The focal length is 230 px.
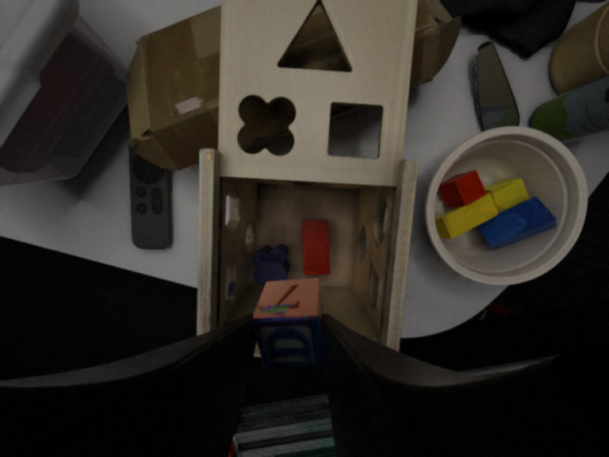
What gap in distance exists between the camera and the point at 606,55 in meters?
0.22

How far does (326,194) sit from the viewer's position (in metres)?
0.27

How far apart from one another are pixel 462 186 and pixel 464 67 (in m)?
0.14

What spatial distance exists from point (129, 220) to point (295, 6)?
0.29m

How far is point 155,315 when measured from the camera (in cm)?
108.7

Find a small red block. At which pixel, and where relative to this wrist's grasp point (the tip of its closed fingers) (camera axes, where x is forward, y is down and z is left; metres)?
[457, 185], offset (0.141, -0.089, -0.171)

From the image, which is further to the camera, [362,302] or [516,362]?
[516,362]

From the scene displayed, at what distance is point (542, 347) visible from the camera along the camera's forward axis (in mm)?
299

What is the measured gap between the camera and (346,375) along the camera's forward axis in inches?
2.15

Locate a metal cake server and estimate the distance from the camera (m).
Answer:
(501, 101), 0.269 m

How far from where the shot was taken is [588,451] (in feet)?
0.03

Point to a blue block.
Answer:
[538,218]

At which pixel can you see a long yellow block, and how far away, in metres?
(460, 220), 0.254 metres

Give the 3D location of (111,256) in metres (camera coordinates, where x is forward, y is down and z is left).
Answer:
(0.301, 0.036, 0.249)

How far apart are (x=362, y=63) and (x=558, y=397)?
0.603 feet

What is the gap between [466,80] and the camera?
27.3 cm

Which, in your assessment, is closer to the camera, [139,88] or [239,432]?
[139,88]

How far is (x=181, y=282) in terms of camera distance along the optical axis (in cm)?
30.3

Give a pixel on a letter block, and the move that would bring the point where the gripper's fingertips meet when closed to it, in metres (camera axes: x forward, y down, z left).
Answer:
(300, 343), offset (-0.008, 0.006, -0.006)

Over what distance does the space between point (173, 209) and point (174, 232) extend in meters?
0.03

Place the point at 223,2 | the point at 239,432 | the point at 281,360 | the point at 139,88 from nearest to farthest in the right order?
the point at 281,360 < the point at 223,2 < the point at 139,88 < the point at 239,432

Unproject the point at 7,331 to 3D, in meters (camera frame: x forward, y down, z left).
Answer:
(1.108, 0.486, 1.407)
